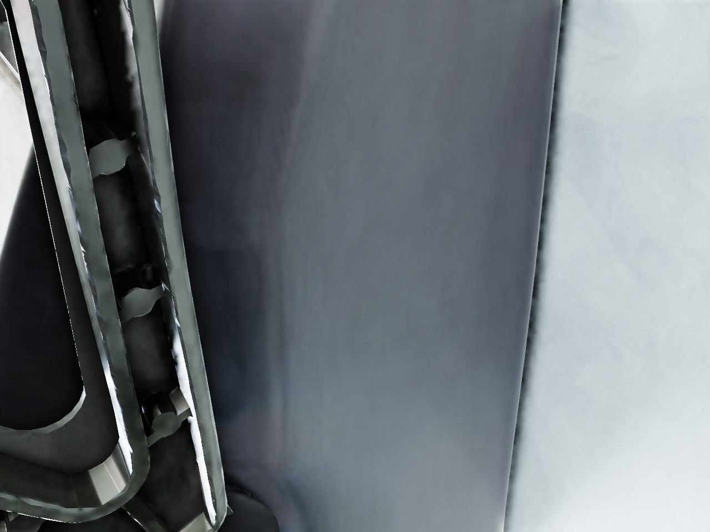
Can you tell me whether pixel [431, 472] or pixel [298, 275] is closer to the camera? pixel [298, 275]
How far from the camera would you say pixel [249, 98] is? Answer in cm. 7.0 cm
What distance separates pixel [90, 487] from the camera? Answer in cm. 7.2 cm
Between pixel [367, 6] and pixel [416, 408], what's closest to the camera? pixel [367, 6]
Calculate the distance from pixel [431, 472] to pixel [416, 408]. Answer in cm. 1.2 cm
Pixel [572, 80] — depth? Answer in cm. 8.5 cm
